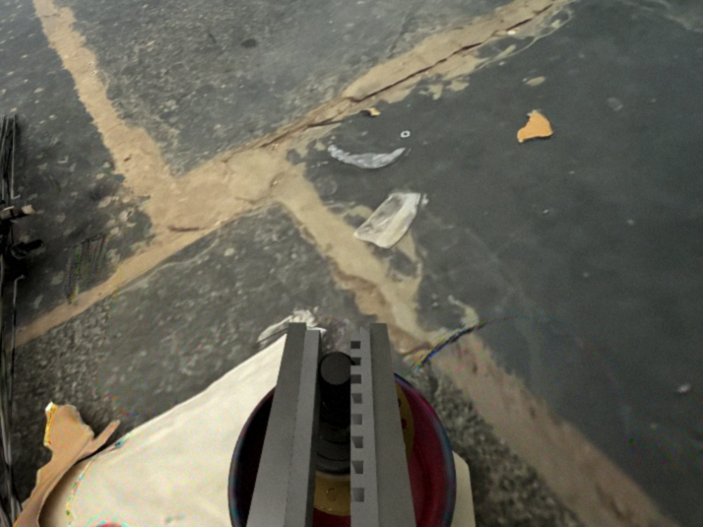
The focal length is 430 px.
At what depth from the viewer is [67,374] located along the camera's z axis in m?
0.33

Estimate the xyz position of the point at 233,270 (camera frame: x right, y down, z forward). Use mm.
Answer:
(-100, 6, 362)

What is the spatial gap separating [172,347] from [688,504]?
1.131 feet

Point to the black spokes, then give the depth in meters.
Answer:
(12, 258), 0.369 meters

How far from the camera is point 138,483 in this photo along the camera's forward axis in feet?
0.86

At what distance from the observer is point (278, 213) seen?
1.283ft

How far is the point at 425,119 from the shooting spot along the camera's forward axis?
0.44 m

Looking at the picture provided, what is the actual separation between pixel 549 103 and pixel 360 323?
0.30 meters

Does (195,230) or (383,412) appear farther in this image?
(195,230)

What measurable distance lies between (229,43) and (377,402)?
0.60 metres

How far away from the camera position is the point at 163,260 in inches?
14.86

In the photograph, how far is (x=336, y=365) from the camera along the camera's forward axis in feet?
0.27

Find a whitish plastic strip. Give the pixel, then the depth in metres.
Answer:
(373, 158), 0.407 metres

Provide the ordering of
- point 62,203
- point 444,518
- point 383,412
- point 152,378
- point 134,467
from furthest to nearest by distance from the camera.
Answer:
point 62,203, point 152,378, point 134,467, point 444,518, point 383,412

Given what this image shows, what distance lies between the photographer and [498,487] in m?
0.25

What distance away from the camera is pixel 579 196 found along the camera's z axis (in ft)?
1.18

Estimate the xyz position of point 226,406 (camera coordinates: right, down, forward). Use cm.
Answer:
(-8.3, 9.6, 28.6)

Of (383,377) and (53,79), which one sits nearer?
(383,377)

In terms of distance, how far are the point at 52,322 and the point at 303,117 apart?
1.001 feet
